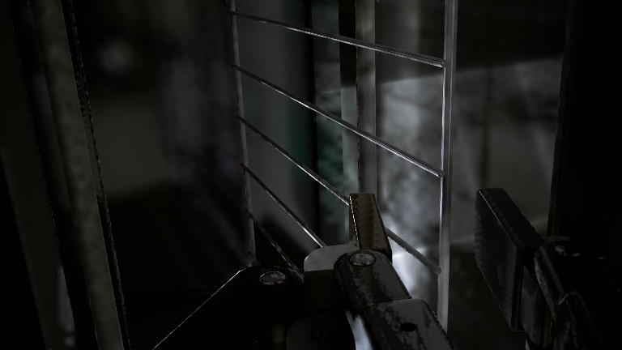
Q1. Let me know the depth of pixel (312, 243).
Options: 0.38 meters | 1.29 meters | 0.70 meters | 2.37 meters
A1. 0.38 meters

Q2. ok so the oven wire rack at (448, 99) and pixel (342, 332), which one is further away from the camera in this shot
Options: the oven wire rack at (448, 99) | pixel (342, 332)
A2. the oven wire rack at (448, 99)

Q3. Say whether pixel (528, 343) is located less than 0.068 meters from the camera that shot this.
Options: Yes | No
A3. No

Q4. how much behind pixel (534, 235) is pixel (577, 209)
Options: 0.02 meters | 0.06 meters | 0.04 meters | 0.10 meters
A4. 0.02 meters

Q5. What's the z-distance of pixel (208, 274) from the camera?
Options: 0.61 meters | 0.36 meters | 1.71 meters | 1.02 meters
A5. 0.36 meters

